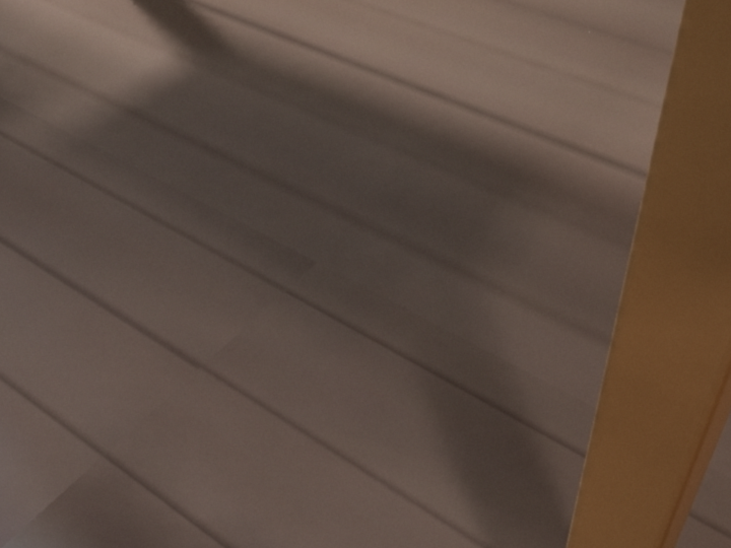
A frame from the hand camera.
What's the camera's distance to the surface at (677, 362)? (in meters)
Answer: around 0.395 meters
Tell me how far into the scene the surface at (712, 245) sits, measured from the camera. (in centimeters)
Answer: around 34.4 centimeters
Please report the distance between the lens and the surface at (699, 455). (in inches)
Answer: around 16.9 inches
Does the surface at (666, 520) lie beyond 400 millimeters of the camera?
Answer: yes
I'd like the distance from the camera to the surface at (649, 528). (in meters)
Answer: around 0.487 meters
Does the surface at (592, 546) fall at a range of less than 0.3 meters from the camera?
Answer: no
